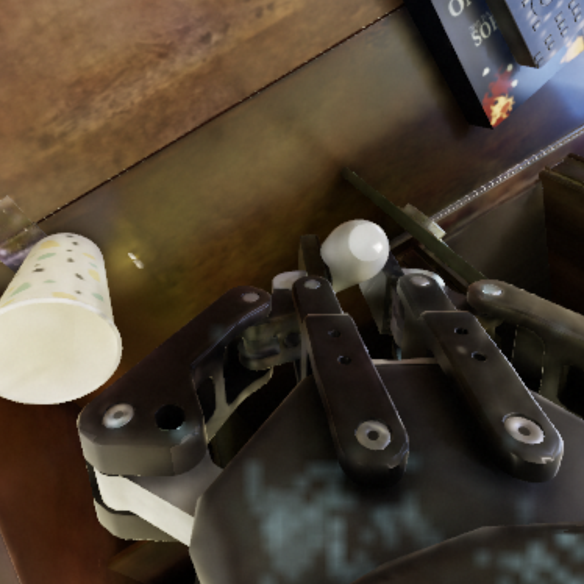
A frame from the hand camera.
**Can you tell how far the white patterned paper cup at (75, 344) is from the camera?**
Approximately 33.3 centimeters.

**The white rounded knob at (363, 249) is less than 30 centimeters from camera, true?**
Yes.

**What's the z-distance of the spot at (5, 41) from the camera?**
Approximately 25.7 centimeters.

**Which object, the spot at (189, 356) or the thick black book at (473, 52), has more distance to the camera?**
The thick black book at (473, 52).

